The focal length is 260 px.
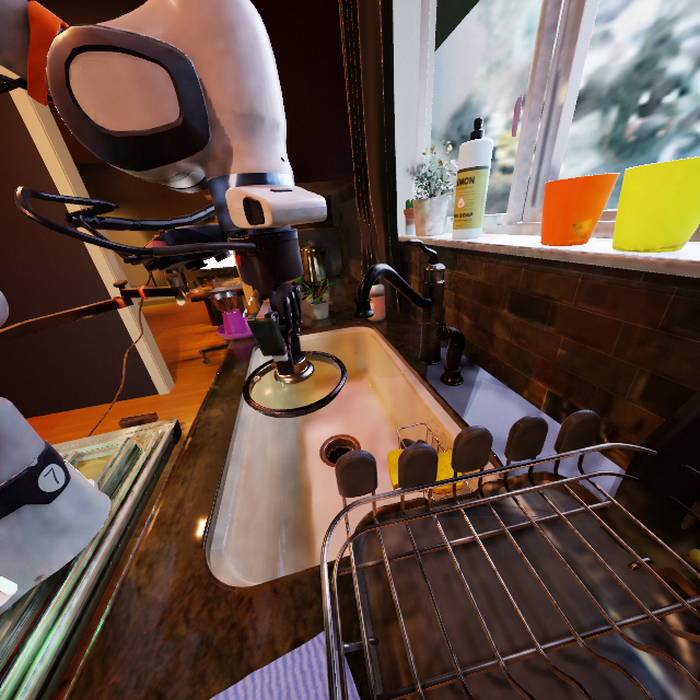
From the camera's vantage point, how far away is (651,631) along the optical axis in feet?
0.701

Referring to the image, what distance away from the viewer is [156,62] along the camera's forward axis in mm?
190

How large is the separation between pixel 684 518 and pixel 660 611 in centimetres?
8.3

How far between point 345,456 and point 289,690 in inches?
7.25

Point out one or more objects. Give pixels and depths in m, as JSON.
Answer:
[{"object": "dish soap bottle", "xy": [474, 179], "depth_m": 0.517}, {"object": "glass pot lid", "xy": [312, 381], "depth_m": 0.366}, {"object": "green leafy potted plant", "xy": [319, 304], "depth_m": 0.973}, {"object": "orange cup", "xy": [563, 209], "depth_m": 0.351}, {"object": "metal dish rack", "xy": [446, 595], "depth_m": 0.245}, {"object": "yellow cup", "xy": [641, 225], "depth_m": 0.277}]

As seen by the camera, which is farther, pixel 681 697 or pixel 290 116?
pixel 290 116

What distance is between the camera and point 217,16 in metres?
0.197

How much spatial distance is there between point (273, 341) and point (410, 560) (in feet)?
0.904

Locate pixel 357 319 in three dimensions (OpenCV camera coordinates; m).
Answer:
(0.026, -0.112, 0.969)

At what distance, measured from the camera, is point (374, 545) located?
28.9 centimetres

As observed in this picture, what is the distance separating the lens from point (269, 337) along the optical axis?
29.3 cm

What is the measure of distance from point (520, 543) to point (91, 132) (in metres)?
0.539

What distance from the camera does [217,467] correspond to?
0.418m

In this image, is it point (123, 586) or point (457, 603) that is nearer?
point (457, 603)

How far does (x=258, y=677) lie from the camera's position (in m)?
0.217

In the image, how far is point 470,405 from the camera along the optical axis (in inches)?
19.45

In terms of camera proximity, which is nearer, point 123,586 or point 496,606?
point 496,606

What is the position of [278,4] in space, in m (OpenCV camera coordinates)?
(-0.259, -1.245, 0.941)
